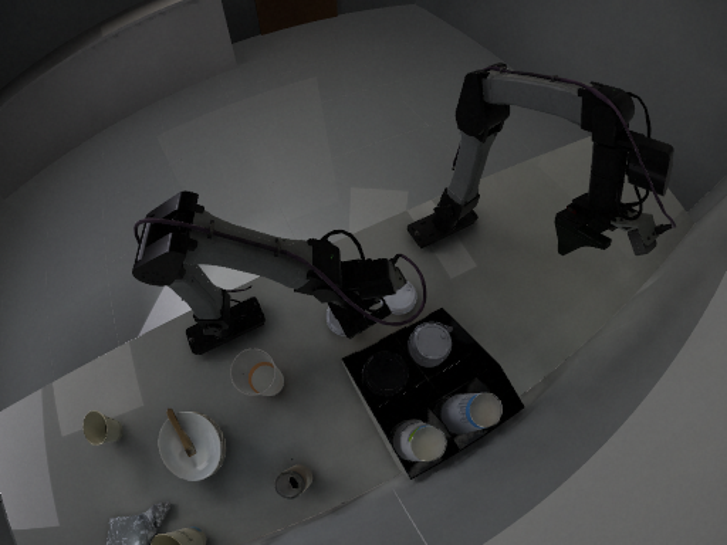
(1) Who's farther from the camera here, the crumpled silvery bag at <148, 520> or the small cream paper cup at <102, 423>?
1: the small cream paper cup
2: the crumpled silvery bag
Solution: 1: the small cream paper cup
(2) Ranking the white lid at <426, 339> and pixel <663, 200> by distance from the camera, which comes out farther?
1: the white lid at <426, 339>
2: pixel <663, 200>
Solution: 2: pixel <663, 200>
(3) quick check: the black lid at <381, 372> or pixel <280, 295> closer to cam?
1: the black lid at <381, 372>
2: pixel <280, 295>
Solution: 1: the black lid at <381, 372>
(4) What is the distance between the camera and the clear container at <259, 365>?
1: 70.6 cm
2: 119.4 cm
3: 24.7 cm
4: 41.7 cm
Solution: 1: 70.6 cm
(5) I want to know how far pixel <388, 327> is from the camera.
1: 149.4 cm
2: 79.9 cm
Solution: 2: 79.9 cm
(6) Depth comparison between pixel <527, 171> and pixel <473, 192>: which is farther?
1: pixel <527, 171>
2: pixel <473, 192>
Solution: 1: pixel <527, 171>
